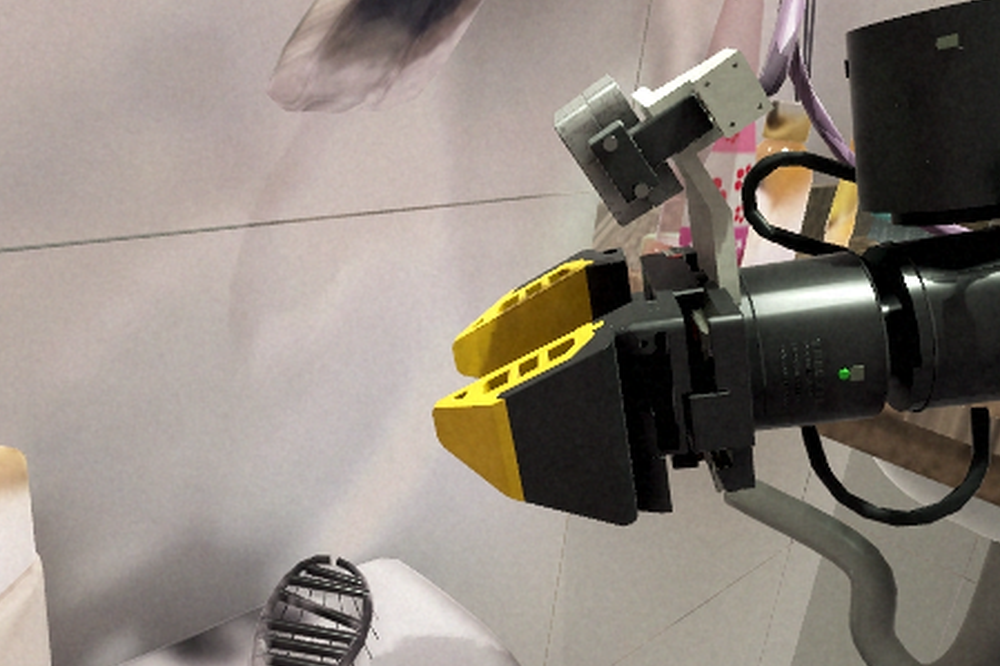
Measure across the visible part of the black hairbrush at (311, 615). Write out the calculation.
Physical span ≈ 5.9 cm
Endpoints: (260, 615), (374, 615)
Span in the image = 374 - 260 = 114 px
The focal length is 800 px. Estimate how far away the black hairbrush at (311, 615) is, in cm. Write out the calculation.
Distance from the camera = focal length * physical span / span in the image = 800 * 5.9 / 114 = 41.4 cm
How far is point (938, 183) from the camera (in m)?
0.238
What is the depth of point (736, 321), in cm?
22.6
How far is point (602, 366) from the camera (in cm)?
23.0
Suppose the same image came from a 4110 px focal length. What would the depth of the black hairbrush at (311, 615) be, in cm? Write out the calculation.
Distance from the camera = focal length * physical span / span in the image = 4110 * 5.9 / 114 = 212.7 cm
